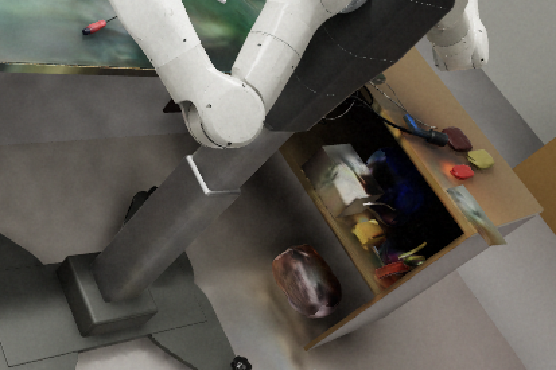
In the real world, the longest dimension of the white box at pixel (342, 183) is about 0.3 meters.
